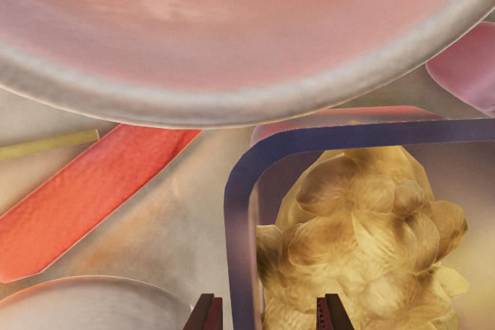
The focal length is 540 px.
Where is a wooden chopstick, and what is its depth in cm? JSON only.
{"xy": [28, 149], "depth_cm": 24.0}
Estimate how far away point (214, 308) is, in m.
0.181
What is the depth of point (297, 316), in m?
0.218
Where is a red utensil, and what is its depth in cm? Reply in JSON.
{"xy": [63, 224], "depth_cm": 25.5}
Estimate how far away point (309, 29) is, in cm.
14.0
